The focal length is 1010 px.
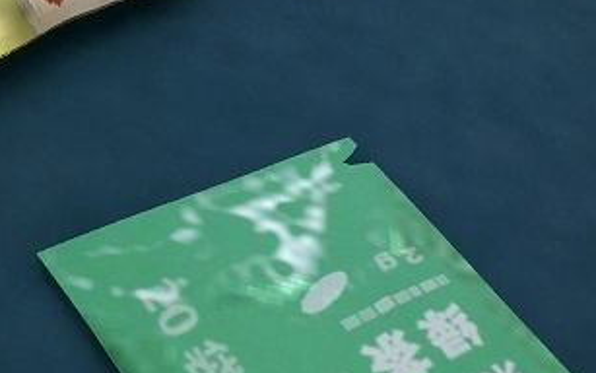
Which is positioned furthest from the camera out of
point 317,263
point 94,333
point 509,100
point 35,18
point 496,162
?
point 509,100

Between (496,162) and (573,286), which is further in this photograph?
(496,162)

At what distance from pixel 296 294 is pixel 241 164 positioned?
4.6 cm

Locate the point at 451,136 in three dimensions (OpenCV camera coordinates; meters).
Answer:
(0.042, -0.014, 0.276)

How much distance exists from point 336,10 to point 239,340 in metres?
0.134

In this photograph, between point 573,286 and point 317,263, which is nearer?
point 317,263

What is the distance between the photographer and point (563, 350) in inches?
9.05

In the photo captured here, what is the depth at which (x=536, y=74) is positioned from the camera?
12.12 inches

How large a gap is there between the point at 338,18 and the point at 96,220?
11.3cm

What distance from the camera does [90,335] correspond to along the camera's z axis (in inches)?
7.96

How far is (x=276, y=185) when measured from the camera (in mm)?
240

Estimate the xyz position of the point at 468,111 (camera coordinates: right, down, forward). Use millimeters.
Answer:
(49, -21, 286)

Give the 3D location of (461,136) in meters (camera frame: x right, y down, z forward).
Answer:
(0.045, -0.014, 0.277)

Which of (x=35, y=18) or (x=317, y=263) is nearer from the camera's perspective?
(x=317, y=263)

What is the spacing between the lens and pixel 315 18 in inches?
11.78

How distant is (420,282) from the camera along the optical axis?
227 millimetres

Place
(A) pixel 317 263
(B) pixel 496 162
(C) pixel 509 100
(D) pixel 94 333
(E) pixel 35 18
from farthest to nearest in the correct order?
1. (C) pixel 509 100
2. (B) pixel 496 162
3. (E) pixel 35 18
4. (A) pixel 317 263
5. (D) pixel 94 333

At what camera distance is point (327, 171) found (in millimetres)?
248

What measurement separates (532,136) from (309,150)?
0.070m

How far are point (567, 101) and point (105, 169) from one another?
144mm

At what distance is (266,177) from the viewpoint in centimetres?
24.2

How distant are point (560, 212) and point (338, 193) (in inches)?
2.53

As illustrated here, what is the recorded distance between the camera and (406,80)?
0.289m
